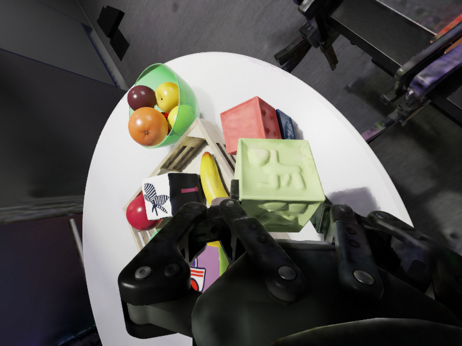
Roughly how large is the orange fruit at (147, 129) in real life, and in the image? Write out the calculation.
Physical size ≈ 7.0 cm
Edge pixels: (147, 106), (147, 146)
Apparent size = 146 - 106 = 40 px
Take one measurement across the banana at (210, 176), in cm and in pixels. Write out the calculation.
Physical size ≈ 3.4 cm
Edge pixels: (201, 181), (218, 174)
Apparent size = √((218 - 201)² + (181 - 174)²) = 18 px
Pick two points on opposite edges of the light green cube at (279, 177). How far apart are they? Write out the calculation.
Physical size ≈ 7.4 cm
Edge pixels: (279, 139), (279, 232)
Apparent size = 232 - 139 = 93 px
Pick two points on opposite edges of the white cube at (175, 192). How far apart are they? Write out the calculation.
Physical size ≈ 10.4 cm
Edge pixels: (144, 199), (200, 188)
Apparent size = √((200 - 144)² + (199 - 188)²) = 57 px
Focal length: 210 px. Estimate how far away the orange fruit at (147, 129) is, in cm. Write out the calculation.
Distance = focal length × physical size / apparent size = 210 × 7.0 / 40 = 36.8 cm
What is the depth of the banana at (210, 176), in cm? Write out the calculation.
Distance = focal length × physical size / apparent size = 210 × 3.4 / 18 = 39.7 cm
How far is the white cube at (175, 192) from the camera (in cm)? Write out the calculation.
Distance = focal length × physical size / apparent size = 210 × 10.4 / 57 = 38.3 cm
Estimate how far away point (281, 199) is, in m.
0.129
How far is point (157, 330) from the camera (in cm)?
7.5
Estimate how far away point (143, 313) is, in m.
0.071
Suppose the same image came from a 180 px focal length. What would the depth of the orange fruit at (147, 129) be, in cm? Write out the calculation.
Distance = focal length × physical size / apparent size = 180 × 7.0 / 40 = 31.5 cm
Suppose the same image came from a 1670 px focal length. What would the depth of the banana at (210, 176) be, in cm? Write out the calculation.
Distance = focal length × physical size / apparent size = 1670 × 3.4 / 18 = 315.4 cm
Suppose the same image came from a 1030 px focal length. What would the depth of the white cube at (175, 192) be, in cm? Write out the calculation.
Distance = focal length × physical size / apparent size = 1030 × 10.4 / 57 = 187.9 cm
